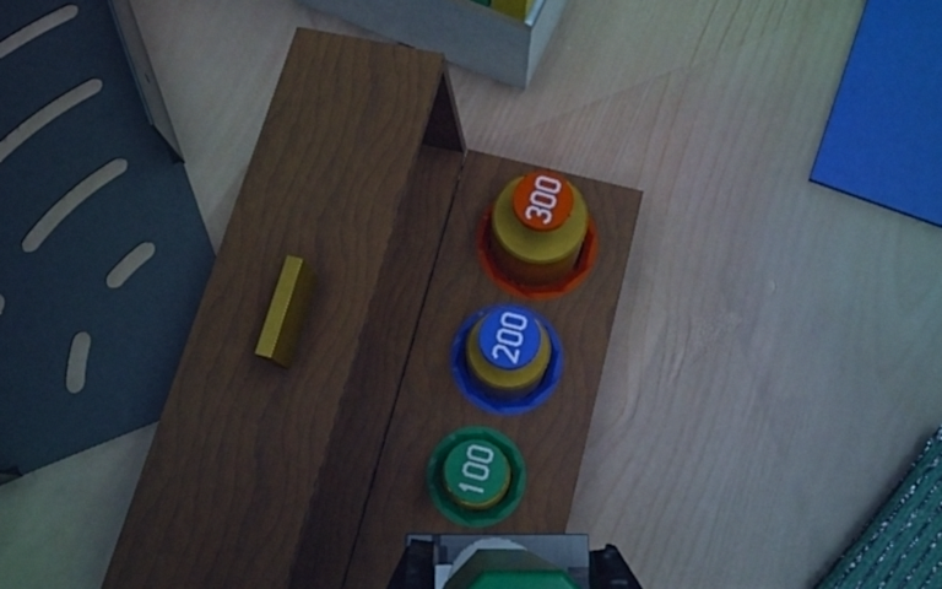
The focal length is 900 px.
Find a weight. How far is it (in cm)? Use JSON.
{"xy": [534, 227], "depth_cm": 30.8}
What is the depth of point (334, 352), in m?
0.269
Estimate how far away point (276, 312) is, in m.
0.255
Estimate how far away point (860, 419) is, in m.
0.359
